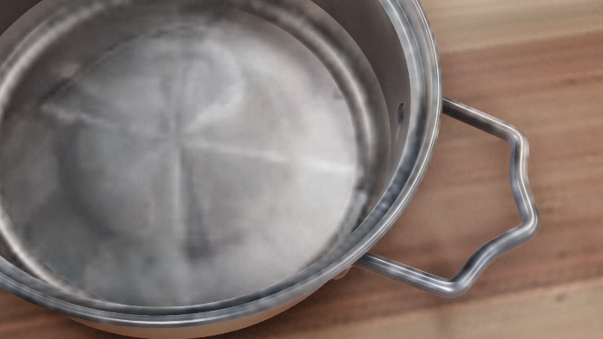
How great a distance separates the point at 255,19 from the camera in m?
0.185

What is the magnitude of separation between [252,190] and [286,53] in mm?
36

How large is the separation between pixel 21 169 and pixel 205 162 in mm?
38

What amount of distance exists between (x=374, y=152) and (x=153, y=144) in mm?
47

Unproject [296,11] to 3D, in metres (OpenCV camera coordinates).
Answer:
(-0.001, -0.036, 0.184)

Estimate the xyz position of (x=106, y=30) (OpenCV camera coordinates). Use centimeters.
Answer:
(-4.5, -3.2, 17.9)

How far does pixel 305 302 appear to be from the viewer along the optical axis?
0.507 ft

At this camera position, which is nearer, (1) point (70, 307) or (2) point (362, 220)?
(1) point (70, 307)

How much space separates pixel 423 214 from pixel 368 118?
24 mm

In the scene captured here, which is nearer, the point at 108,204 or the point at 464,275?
the point at 464,275

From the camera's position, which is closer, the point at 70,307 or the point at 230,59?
the point at 70,307

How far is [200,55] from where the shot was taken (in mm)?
178

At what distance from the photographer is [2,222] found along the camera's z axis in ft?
0.506

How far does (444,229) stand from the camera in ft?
0.542

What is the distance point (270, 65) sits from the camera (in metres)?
0.179

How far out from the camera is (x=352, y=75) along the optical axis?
178mm

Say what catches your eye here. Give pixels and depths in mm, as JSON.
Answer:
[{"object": "silver metal container", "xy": [189, 39], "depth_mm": 180}]

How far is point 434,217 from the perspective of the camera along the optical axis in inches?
6.55
